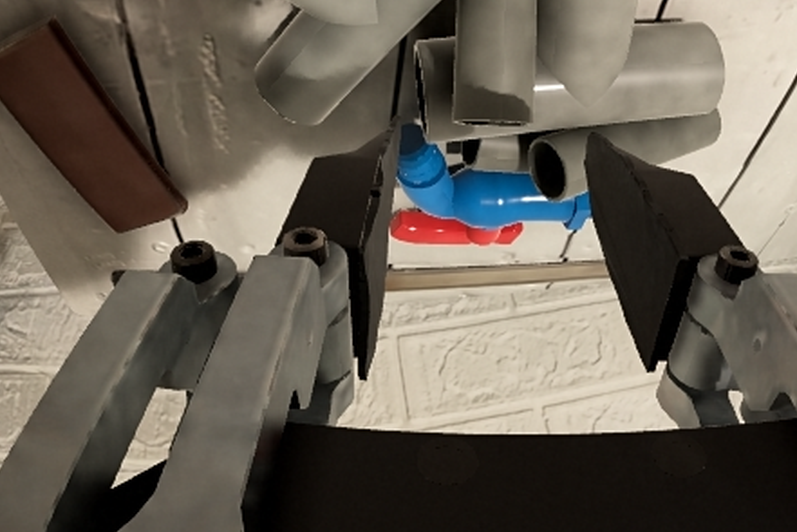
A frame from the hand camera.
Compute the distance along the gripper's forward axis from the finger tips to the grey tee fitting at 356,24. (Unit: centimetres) 2.9 centimetres
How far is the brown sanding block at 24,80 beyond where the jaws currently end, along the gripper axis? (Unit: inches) 1.3 inches
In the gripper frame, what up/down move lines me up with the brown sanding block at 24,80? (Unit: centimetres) up: 1.0 centimetres
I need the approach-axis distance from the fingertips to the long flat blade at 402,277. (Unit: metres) 0.107 metres
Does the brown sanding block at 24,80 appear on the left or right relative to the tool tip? left
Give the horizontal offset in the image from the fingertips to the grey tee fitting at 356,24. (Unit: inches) left: 1.3 inches
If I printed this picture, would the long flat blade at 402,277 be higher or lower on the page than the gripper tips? lower
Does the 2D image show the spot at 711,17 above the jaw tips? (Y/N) Y
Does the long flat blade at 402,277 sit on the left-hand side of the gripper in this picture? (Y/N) Y
